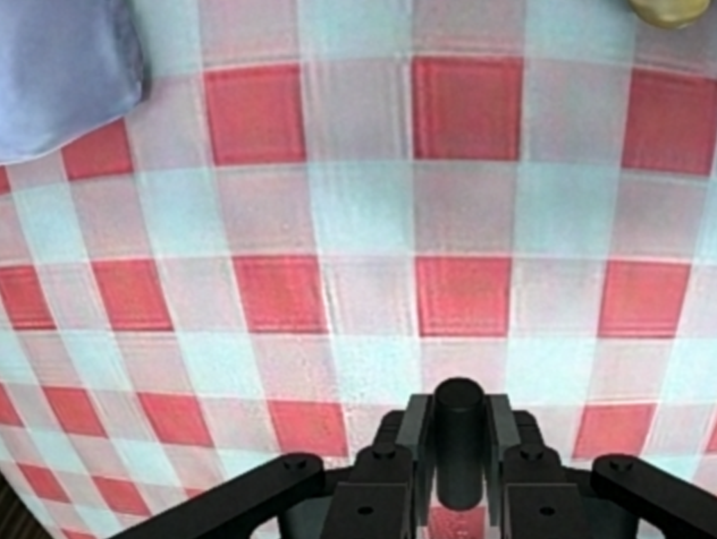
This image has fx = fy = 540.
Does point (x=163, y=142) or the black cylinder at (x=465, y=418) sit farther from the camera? point (x=163, y=142)
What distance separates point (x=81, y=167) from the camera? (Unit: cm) about 23 cm
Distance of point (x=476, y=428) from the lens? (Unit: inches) about 5 in
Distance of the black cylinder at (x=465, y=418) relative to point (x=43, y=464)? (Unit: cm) about 36 cm
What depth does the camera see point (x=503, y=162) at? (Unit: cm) about 20 cm
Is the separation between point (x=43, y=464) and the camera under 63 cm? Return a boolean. true
